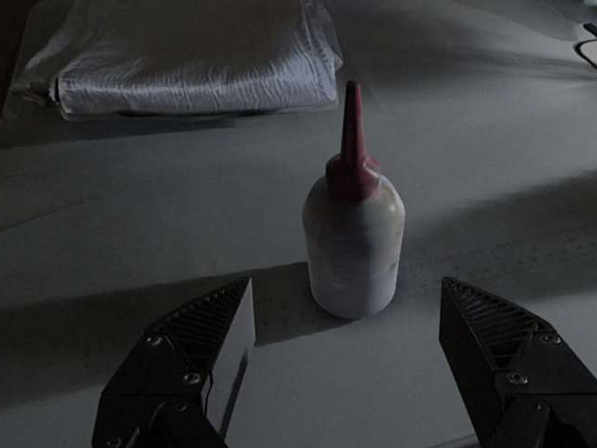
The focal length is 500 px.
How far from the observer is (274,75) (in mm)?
355

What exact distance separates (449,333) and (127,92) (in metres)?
0.27

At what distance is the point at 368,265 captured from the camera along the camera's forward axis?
0.746 feet

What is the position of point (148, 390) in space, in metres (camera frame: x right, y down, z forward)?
(-0.035, 0.040, 0.122)

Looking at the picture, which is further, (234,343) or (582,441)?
(234,343)

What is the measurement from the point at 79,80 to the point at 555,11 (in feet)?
1.43

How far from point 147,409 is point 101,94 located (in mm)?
277

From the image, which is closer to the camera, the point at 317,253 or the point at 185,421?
the point at 185,421

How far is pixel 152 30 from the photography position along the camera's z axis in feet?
1.31

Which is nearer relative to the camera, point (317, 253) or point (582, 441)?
point (582, 441)

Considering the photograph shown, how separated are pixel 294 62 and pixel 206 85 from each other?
6.4 cm

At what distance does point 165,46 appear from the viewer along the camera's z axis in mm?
382

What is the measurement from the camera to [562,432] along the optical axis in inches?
4.08

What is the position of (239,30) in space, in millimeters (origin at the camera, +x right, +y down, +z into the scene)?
(-43, -147, 389)

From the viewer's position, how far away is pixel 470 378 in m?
0.14

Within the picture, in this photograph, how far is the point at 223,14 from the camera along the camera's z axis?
407mm

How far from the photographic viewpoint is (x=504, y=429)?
0.336 ft

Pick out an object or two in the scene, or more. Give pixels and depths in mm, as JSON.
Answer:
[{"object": "squeeze bottle", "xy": [347, 270], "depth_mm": 230}]
